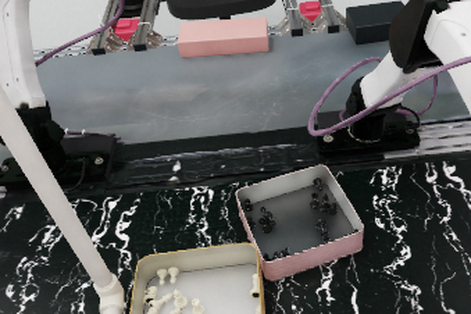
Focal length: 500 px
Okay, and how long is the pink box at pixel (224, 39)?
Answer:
9 inches
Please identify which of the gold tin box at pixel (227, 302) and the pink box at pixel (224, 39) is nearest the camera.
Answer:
the gold tin box
